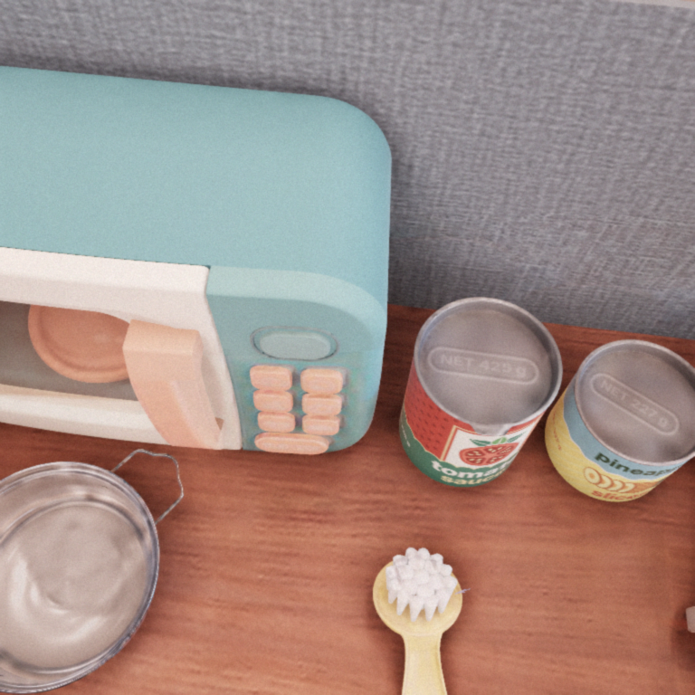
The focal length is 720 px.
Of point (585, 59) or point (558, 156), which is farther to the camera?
point (558, 156)

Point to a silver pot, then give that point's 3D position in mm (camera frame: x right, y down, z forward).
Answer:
[58, 620], at (-135, 127, 336)

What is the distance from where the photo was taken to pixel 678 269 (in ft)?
1.247

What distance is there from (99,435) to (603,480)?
0.256 metres

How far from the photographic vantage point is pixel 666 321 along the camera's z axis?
0.424 m

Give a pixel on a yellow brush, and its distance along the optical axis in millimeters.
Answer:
(407, 585), 321 millimeters

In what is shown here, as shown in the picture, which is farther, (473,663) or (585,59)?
(473,663)

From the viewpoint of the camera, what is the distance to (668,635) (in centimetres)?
34.1

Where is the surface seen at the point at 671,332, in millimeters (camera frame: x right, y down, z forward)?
(195, -9, 433)

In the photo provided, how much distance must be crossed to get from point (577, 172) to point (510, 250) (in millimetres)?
64

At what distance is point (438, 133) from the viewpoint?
0.318 meters

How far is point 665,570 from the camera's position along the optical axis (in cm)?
35.6

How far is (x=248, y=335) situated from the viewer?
0.894 feet

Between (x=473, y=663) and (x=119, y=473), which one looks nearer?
(x=473, y=663)

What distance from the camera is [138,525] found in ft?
1.170

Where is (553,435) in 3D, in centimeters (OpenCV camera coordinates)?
(10.7, 4.6, 37.3)

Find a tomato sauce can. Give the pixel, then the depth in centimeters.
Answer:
(455, 456), 33.8 centimeters

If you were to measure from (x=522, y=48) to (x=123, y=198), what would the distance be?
162 millimetres

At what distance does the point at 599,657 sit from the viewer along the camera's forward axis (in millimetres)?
336

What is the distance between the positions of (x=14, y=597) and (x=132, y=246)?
193 mm
